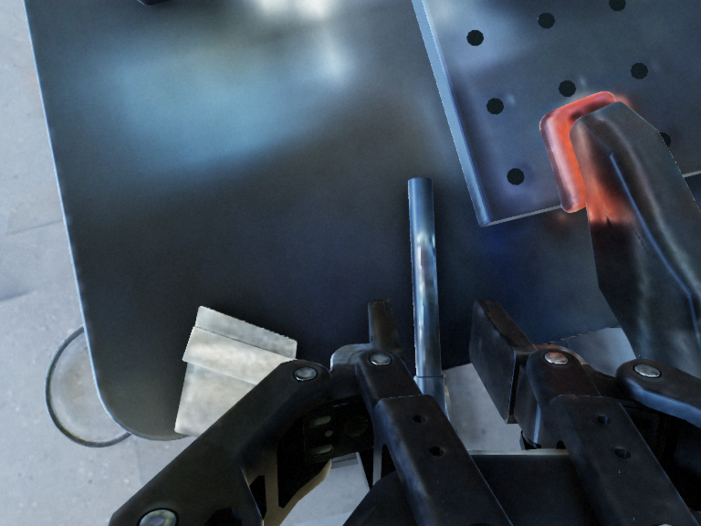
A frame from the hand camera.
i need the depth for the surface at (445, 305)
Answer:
Relative to the camera, the surface at (445, 305) sits at a depth of 18.6 centimeters.
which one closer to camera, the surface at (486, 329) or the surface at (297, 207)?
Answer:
Comparing the surface at (486, 329) with the surface at (297, 207), the nearer to the camera is the surface at (486, 329).
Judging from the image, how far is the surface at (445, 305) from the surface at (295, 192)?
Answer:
As the crow flies, the surface at (445, 305) to the surface at (295, 192) is 6.8 centimeters.
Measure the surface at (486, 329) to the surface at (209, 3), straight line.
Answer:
The segment joining the surface at (486, 329) and the surface at (209, 3) has a length of 15.6 centimeters.
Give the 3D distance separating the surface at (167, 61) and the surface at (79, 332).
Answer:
A string stretched from the surface at (167, 61) to the surface at (79, 332) would measure 88.7 centimeters.
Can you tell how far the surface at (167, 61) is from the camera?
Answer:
The distance from the camera to the surface at (167, 61) comes out to 19.2 centimeters.
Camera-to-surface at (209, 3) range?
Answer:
The camera is separated from the surface at (209, 3) by 19.4 centimeters.
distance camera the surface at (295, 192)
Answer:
Relative to the camera, the surface at (295, 192) sits at a depth of 18.8 centimeters.
